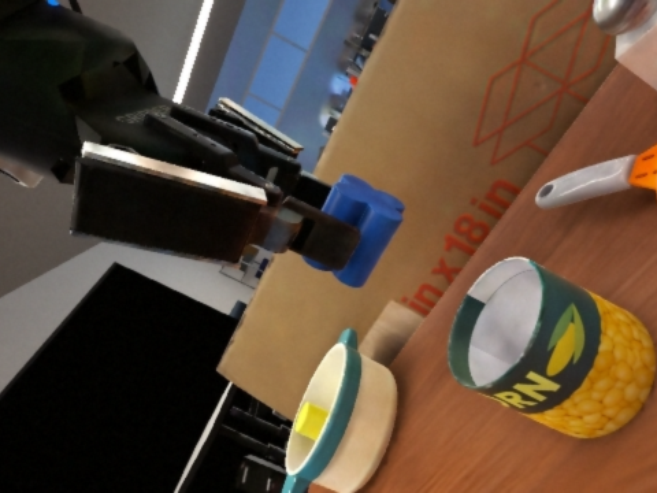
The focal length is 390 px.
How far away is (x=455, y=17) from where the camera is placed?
0.32m

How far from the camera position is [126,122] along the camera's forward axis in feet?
0.53

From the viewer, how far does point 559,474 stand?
0.563 ft

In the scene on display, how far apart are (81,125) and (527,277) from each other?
0.21 metres

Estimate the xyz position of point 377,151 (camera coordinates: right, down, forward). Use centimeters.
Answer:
(4.7, -9.1, 37.1)

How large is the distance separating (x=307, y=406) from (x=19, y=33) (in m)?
0.36

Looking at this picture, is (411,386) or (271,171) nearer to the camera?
(271,171)

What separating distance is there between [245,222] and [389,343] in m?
0.33

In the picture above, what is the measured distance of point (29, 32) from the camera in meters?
0.15

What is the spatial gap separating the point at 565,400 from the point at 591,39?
0.950ft

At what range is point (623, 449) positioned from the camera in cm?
15.1

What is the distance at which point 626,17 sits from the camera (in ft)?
0.54

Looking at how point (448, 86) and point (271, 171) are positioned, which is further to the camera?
point (448, 86)

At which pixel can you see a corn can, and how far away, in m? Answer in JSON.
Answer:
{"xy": [560, 362], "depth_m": 0.147}

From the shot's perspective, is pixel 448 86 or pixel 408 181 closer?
pixel 448 86

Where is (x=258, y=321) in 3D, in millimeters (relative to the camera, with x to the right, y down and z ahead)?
(-85, 90, 471)

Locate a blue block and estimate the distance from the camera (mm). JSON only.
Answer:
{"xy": [381, 208], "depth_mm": 175}

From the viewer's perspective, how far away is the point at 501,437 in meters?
0.21

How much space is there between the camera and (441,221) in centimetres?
37.6
